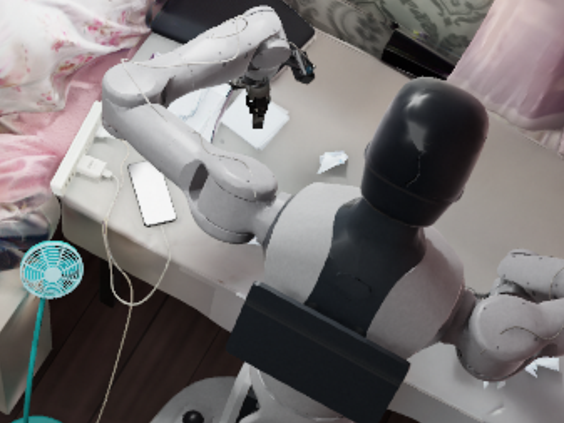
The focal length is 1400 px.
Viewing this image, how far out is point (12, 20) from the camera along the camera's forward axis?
2724 millimetres

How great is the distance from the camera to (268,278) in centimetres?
221.2

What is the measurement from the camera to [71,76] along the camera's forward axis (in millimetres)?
2985

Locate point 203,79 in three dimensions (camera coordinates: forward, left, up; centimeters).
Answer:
(249.3, 14.1, 23.7)

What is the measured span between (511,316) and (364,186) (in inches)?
13.80

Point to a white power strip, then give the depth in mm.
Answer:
(61, 186), 2842 mm

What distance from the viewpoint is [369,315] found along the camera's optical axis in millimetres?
2148

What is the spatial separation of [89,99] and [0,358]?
1.995 ft

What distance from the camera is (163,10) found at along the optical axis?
10.131 feet

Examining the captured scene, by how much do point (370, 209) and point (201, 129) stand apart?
96.2cm

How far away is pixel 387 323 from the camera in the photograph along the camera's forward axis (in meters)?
2.15

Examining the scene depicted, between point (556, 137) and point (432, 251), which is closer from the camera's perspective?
point (432, 251)

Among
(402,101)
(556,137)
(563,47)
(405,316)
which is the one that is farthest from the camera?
(556,137)

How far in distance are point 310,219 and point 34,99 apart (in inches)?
37.02

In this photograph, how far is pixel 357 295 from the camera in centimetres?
213.5

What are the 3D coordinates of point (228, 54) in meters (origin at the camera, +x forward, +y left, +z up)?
(2.498, 0.096, 0.282)

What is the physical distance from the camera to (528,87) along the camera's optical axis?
2.95 metres

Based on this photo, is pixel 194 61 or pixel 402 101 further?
pixel 194 61
